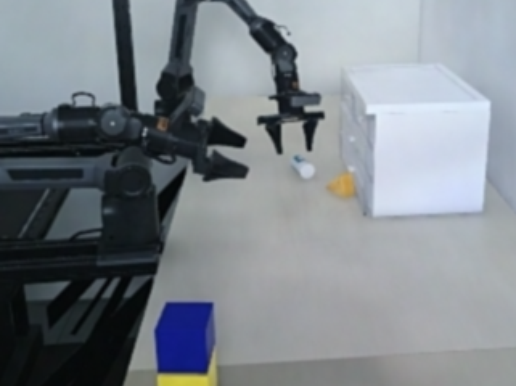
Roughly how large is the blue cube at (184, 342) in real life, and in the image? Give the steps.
Physical span ≈ 8.1 cm
Edges: (184, 302), (184, 372)
Span in pixels = 372 − 302 = 70 px
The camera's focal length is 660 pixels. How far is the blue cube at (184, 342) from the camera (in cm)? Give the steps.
Distance from the camera = focal length × physical span / span in pixels = 660 × 8.1 / 70 = 76.4 cm
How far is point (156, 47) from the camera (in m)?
2.149
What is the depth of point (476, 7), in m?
1.583
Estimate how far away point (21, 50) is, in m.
2.125
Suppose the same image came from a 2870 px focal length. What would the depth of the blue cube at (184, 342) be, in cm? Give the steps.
Distance from the camera = focal length × physical span / span in pixels = 2870 × 8.1 / 70 = 332.1 cm
